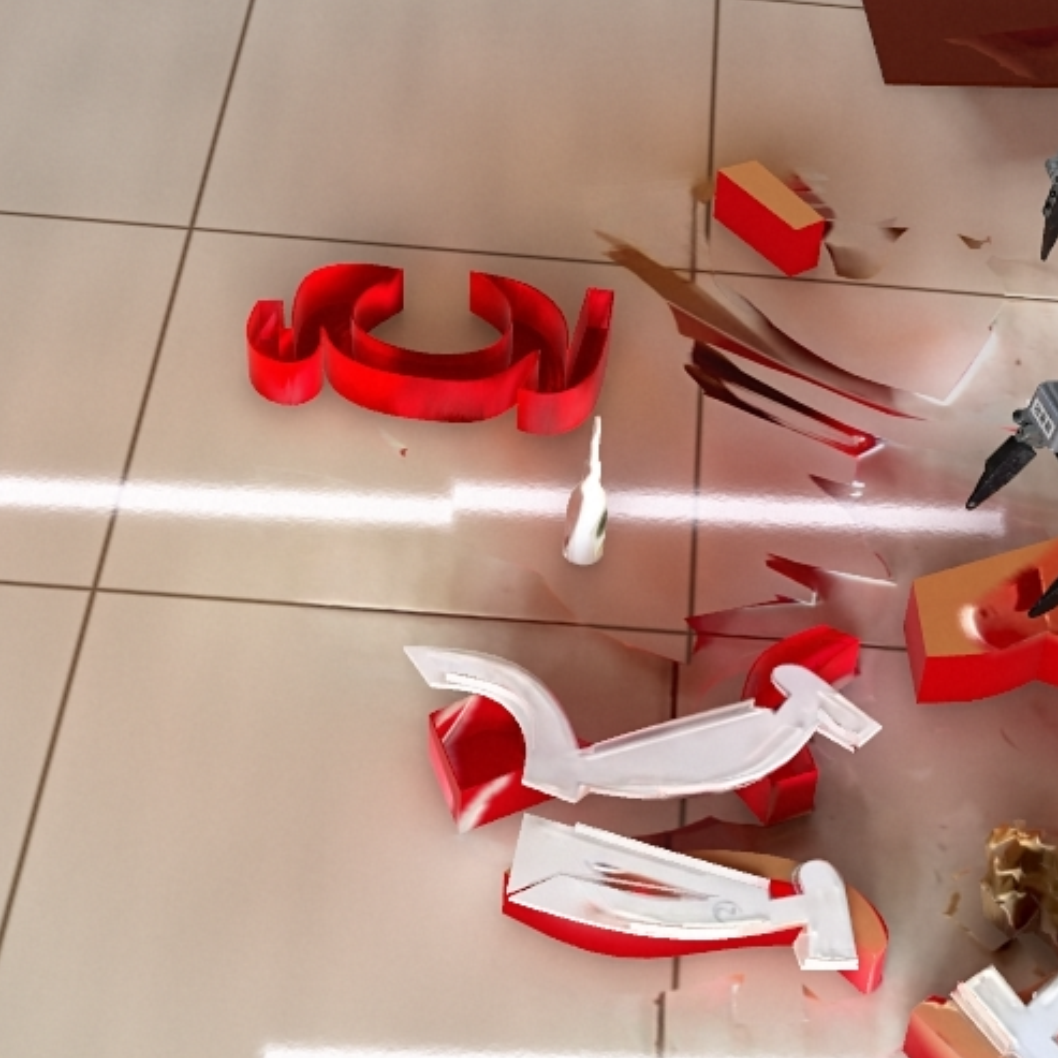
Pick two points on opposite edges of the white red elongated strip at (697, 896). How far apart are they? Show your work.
Physical size ≈ 21.0 cm
Edges: (511, 867), (849, 920)
Size in pixels = sqrt((849 - 511)^2 + (920 - 867)^2) = 342 px
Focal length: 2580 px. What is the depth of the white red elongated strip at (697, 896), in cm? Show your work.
Depth = focal length * physical size / size in pixels = 2580 * 21.0 / 342 = 158.4 cm
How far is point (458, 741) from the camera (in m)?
1.707
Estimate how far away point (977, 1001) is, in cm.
153.9
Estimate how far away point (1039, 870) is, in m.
1.644
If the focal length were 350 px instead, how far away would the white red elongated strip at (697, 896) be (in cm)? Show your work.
Depth = focal length * physical size / size in pixels = 350 * 21.0 / 342 = 21.5 cm
